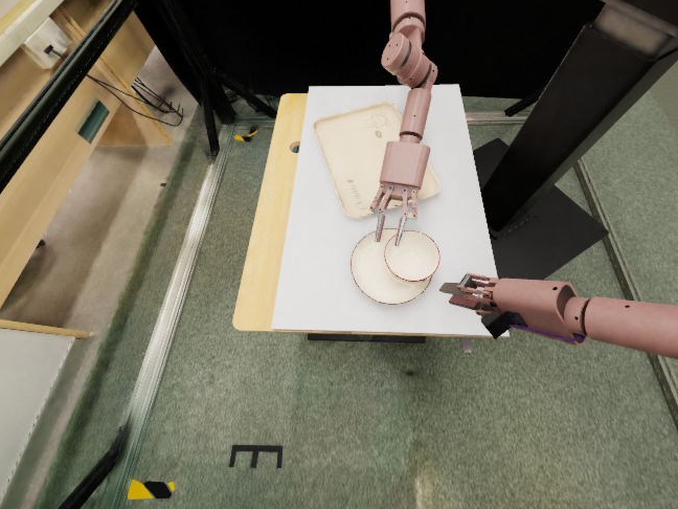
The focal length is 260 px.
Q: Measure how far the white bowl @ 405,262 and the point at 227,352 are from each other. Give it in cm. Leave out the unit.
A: 95.1
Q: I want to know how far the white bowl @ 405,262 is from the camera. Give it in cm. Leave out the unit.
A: 58.2
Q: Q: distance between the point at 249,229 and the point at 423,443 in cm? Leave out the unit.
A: 123.9
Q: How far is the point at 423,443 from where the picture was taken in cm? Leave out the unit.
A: 95.3
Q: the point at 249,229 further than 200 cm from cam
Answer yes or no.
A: no
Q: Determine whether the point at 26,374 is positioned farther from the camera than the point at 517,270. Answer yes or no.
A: yes
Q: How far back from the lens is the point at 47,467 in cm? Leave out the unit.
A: 107.6
